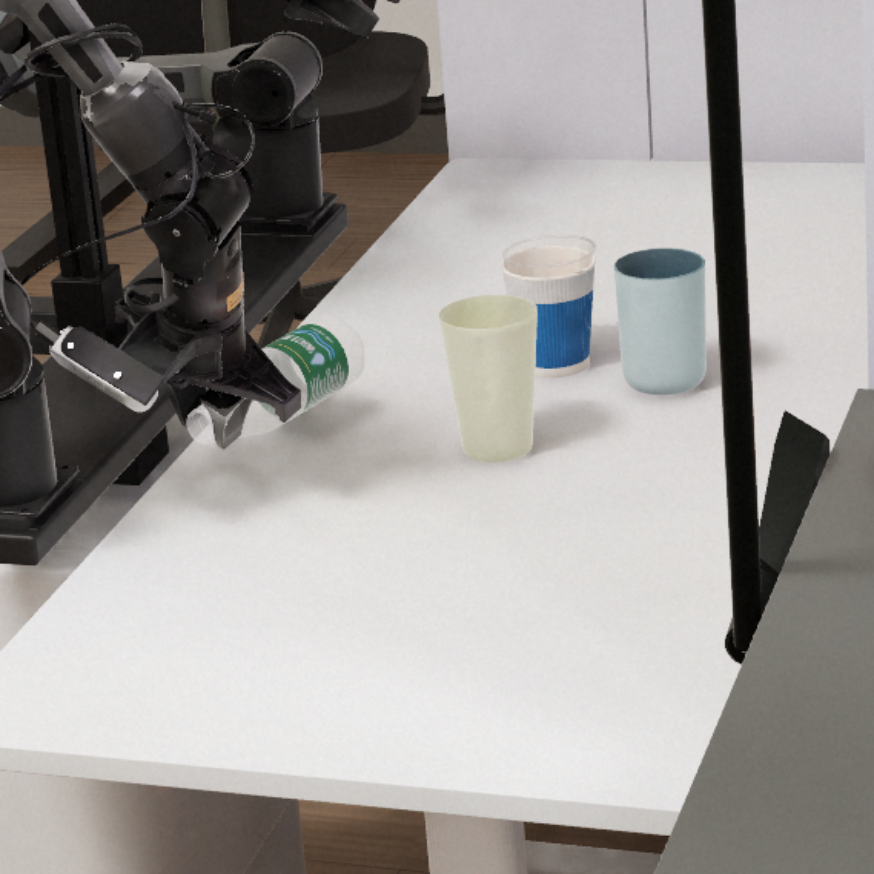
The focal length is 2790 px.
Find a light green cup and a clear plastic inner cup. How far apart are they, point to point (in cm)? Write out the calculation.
Light green cup: pixel (487, 324), depth ≈ 213.2 cm
Clear plastic inner cup: pixel (527, 252), depth ≈ 227.9 cm
Gap in the image plane ≈ 7.5 cm
Depth gap = 227.9 − 213.2 = 14.7 cm
Distance = √(gap in the image plane² + depth gap²) = √(7.5² + 14.7²) = 16.5 cm
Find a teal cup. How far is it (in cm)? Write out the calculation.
Position in the image: (662, 352)
Opposite edges: (659, 247), (663, 394)
Apparent size = √((663 − 659)² + (394 − 247)²) = 147 px
Real size ≈ 12.0 cm
Depth = focal length × real size / apparent size = 2790 × 12.0 / 147 = 227.8 cm
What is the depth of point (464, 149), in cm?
281.1
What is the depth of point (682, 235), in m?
2.548
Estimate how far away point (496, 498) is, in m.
2.056
